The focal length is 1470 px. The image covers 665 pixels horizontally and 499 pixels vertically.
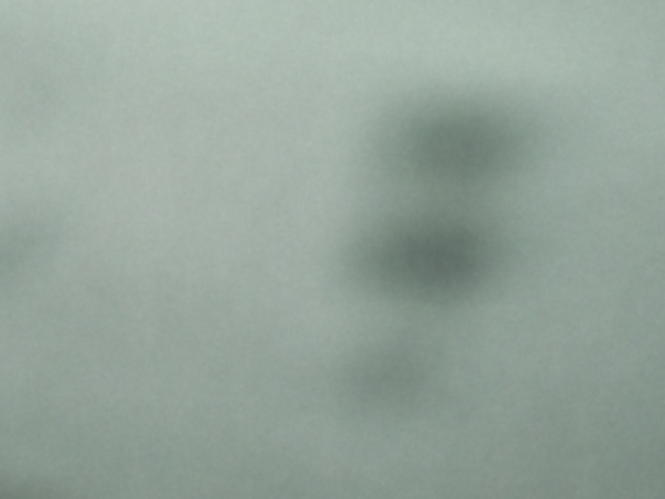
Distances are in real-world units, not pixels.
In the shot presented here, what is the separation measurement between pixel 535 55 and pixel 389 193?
0.72 inches

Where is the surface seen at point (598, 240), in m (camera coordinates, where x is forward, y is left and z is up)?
(0.136, -0.024, 0.001)

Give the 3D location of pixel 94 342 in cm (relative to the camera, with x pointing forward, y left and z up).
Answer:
(13.2, 2.1, -0.8)

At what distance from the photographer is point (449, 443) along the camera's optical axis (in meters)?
0.136

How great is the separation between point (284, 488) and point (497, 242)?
0.096 feet

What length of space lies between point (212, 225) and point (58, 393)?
0.067 feet

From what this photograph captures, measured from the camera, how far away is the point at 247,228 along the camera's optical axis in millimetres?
133

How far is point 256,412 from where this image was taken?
134mm

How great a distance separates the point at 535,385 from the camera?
0.137 m

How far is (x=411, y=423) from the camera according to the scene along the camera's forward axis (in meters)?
0.135

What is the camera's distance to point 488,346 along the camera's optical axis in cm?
13.6

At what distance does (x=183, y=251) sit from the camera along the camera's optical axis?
0.132 m

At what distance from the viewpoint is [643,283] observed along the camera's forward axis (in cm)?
13.7

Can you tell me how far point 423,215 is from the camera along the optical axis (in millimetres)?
134

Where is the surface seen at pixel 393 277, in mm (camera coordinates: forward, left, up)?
(134, -5, -2)
